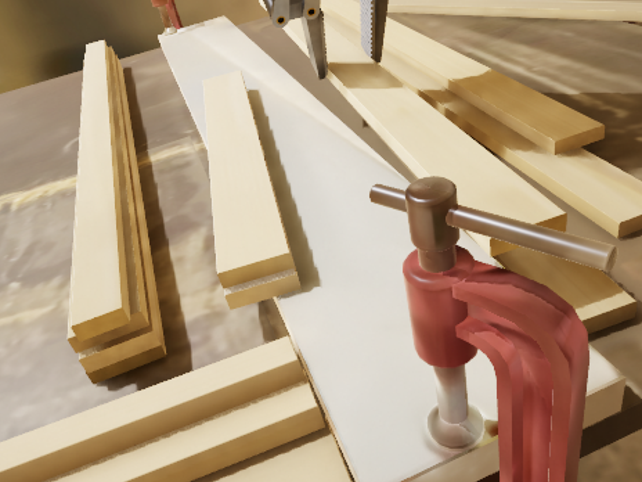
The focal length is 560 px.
Point (258, 438) appears at a camera distance of 19.6 centimetres.
The red clamp at (529, 359) sits 13.8 centimetres from the camera.
From the lens, the long tan wood strip at (71, 438) is about 21.1 centimetres away.
